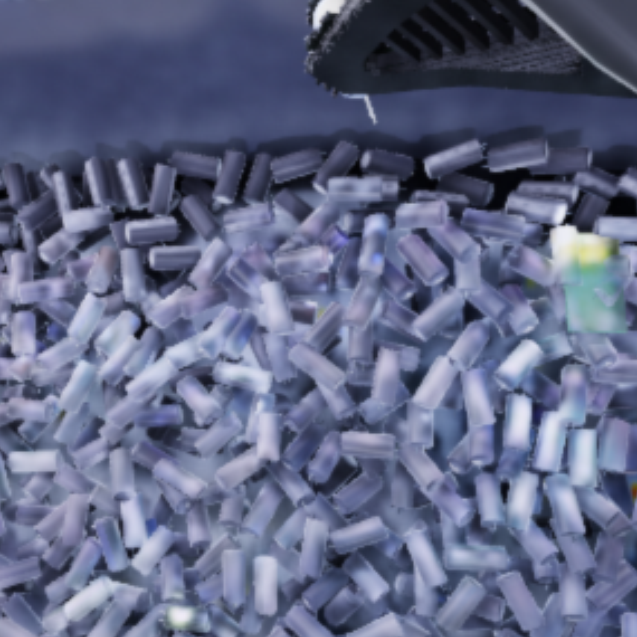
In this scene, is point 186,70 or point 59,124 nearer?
point 186,70

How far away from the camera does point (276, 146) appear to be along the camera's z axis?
0.388m

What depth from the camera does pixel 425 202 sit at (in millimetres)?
339

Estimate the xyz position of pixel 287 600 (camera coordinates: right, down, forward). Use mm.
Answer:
(-19, 164, 371)

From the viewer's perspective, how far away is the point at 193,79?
328 mm

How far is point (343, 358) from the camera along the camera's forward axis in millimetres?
365

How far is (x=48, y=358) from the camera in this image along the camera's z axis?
36.0 centimetres

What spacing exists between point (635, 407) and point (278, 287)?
0.666 ft

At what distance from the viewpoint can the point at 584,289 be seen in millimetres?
340

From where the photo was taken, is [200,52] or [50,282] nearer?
[200,52]

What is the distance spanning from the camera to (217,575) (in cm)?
35.9

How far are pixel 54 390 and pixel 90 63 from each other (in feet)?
0.626

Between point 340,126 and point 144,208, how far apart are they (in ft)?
0.408

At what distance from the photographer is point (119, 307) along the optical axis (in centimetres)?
36.9

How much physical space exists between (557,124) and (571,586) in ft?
0.767

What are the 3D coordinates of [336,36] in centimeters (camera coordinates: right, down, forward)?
(0.3, -6.3, 15.6)

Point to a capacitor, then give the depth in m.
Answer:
[474, 591], 0.335 m
